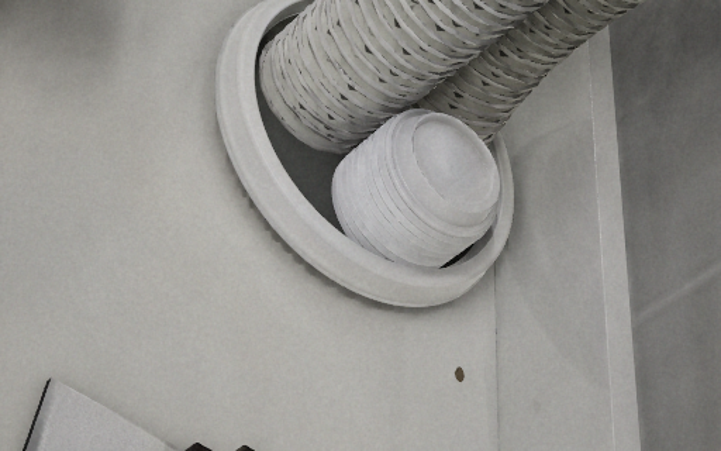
Give me the range from the camera to point (151, 448). Answer in millimetres. Tell me briefly.
Looking through the camera, point (151, 448) is about 957 mm away.
Report the depth difference of the stacked plastic lid at (347, 213) with respect to point (92, 405). Answer in millimetres. Use a full sentence.
Depth-wise, the stacked plastic lid at (347, 213) exceeds point (92, 405) by 159 mm.
Tell me the distance from the viewpoint to point (107, 430). Answer in millimetres. Tell me briefly.
By my estimate, point (107, 430) is 946 mm from the camera.
Tell me the distance from the viewpoint to point (472, 106). Answer in millimetres. Tell me briefly.
The camera is separated from point (472, 106) by 1149 mm.
Estimate how far from the lens point (499, 227) is. Answer in millimetres. Tell me briefly.
Measured from the camera, point (499, 227) is 1184 mm away.
depth of point (309, 233)
Answer in millimetres. Use a full sentence.
Relative to the camera, point (309, 233) sits at a depth of 1080 mm.
What's the depth of point (280, 141) in this frame? Answer in millimetres. Tell me briefly.
Looking through the camera, point (280, 141) is about 1113 mm away.
